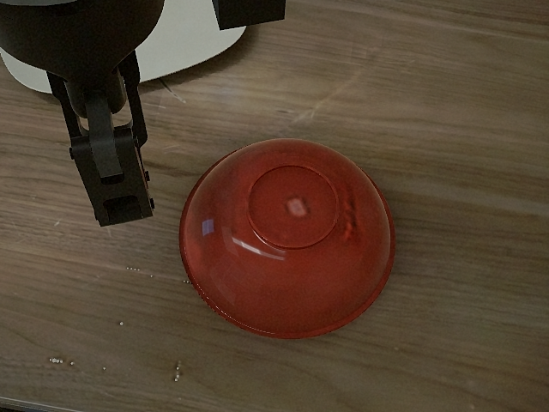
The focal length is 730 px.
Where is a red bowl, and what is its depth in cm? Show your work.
Location: (257, 217)
Opposite edges: (178, 238), (395, 238)
Apparent size = 395 - 178 = 217 px
True size: about 16.5 cm
Distance = focal length * true size / apparent size = 730 * 16.5 / 217 = 55.5 cm
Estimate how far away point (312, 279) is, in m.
0.502
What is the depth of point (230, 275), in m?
0.508
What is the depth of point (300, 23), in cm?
65.1
